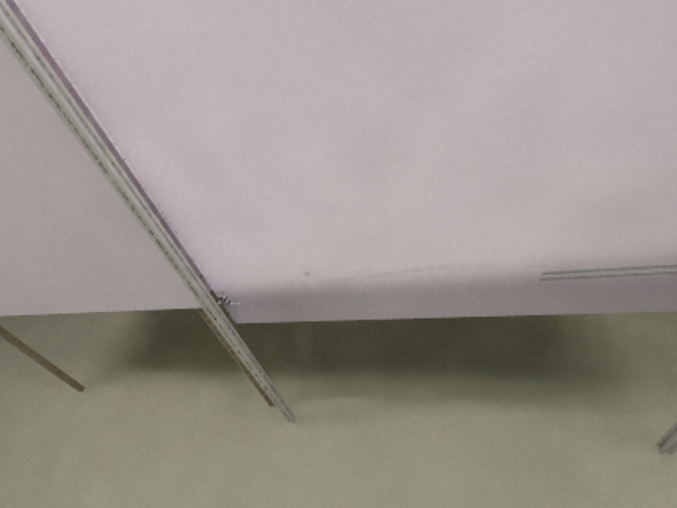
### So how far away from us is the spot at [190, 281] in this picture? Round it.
Approximately 96 centimeters.

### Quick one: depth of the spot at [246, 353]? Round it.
Approximately 120 centimeters.

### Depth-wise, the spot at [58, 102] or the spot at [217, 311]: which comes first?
The spot at [58, 102].

